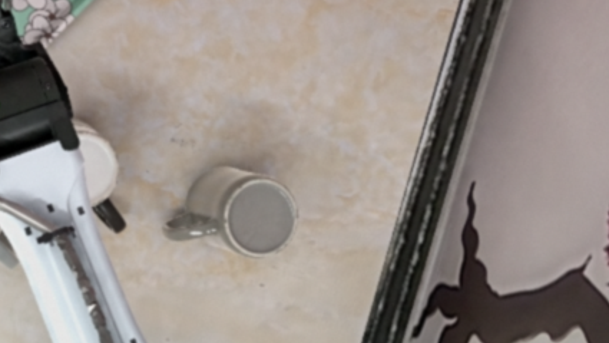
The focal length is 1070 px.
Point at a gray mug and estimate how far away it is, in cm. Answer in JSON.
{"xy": [227, 221], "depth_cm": 96.7}
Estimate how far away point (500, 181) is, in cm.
113.9
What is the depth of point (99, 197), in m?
0.943
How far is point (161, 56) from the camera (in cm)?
106.7
